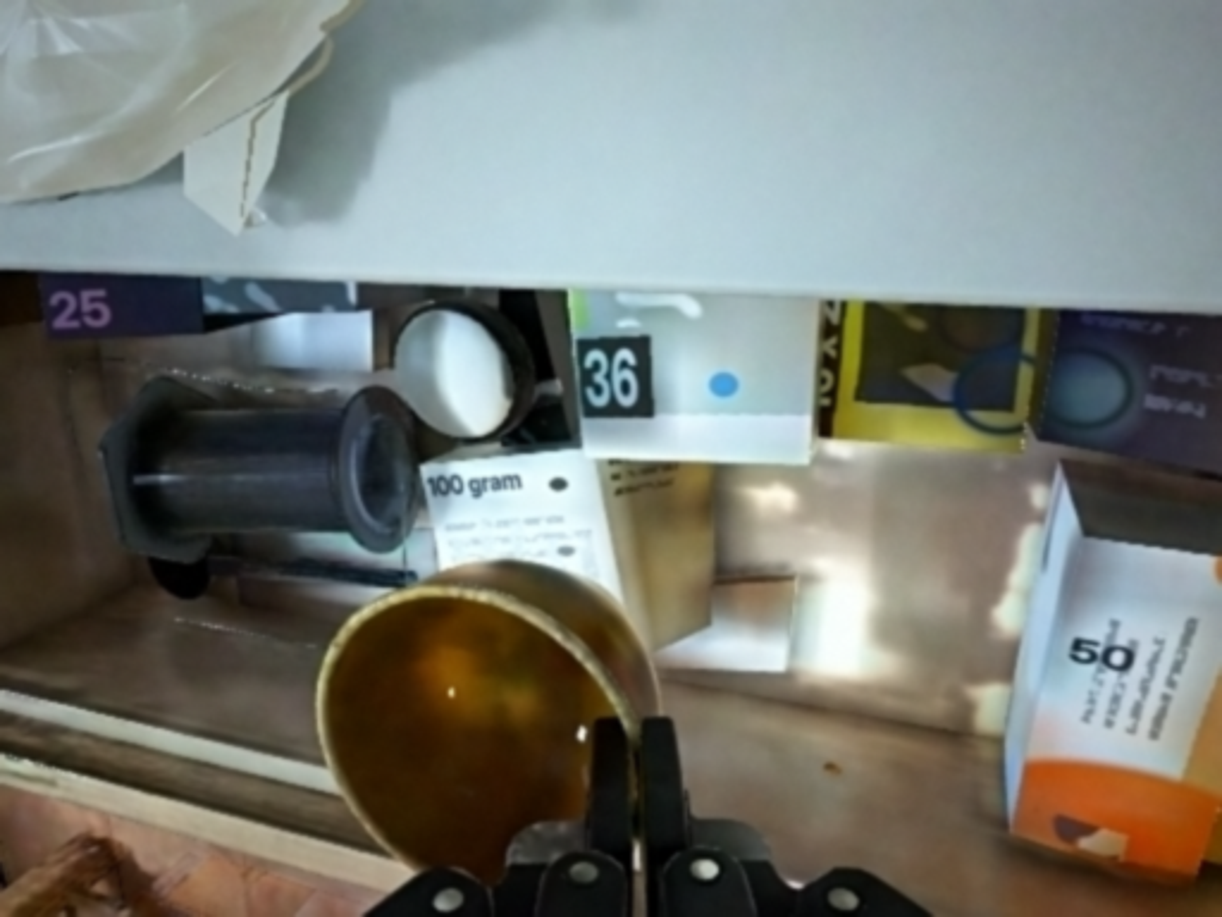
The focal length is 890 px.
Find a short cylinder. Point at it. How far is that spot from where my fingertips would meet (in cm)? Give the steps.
Where the fingertips would meet: pixel (635, 759), depth ≈ 17.2 cm
Short cylinder: pixel (483, 383), depth ≈ 38.6 cm
Forward = object depth − fingertip depth = 38.6 − 17.2 = 21.4 cm
Right of the fingertips ≈ -6.0 cm
Down from the fingertips ≈ -9.1 cm
Distance = √(forward² + right² + down²) = √(21.4² + (-6.0)² + (-9.1)²) = 24.0 cm
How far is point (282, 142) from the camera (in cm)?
22.9
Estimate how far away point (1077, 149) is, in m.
0.172
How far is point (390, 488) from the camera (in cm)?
47.5
